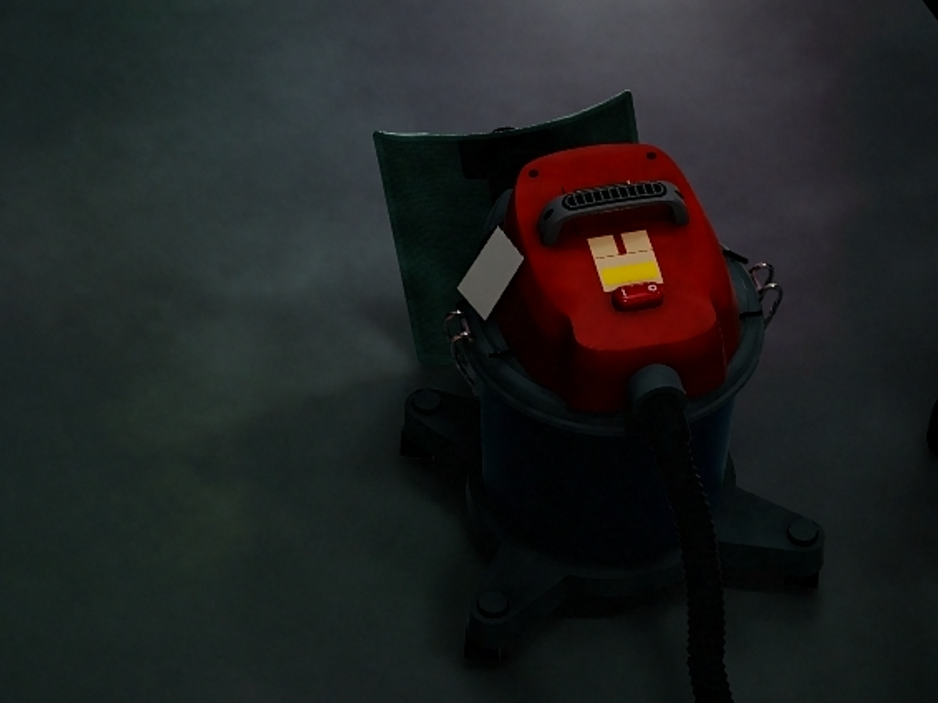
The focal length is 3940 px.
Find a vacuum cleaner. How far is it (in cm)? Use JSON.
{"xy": [549, 307], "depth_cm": 372.1}
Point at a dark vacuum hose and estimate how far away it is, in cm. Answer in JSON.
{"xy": [706, 586], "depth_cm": 363.0}
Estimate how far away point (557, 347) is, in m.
3.72
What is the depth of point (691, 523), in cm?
363.7
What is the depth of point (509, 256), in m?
3.76
